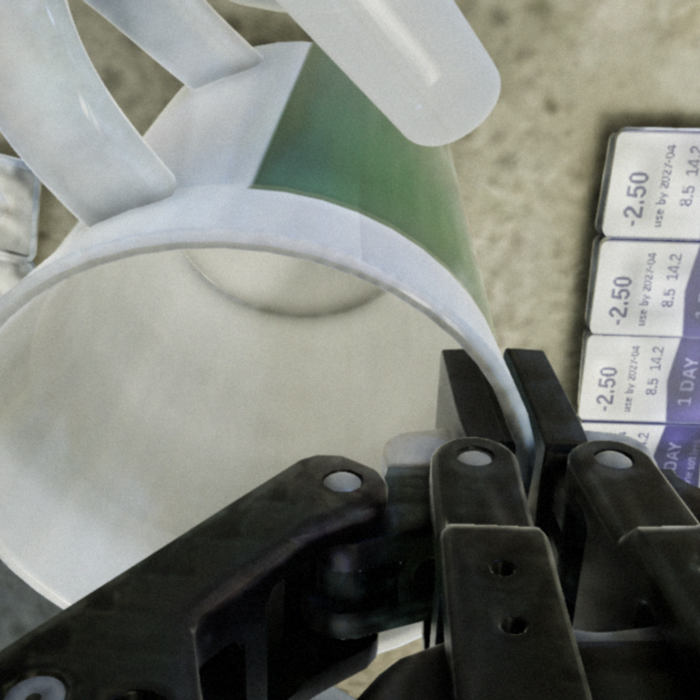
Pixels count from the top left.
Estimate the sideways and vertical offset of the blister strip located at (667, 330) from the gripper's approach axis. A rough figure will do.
6 centimetres right; 2 centimetres down
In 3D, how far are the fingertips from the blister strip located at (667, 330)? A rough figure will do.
~11 centimetres
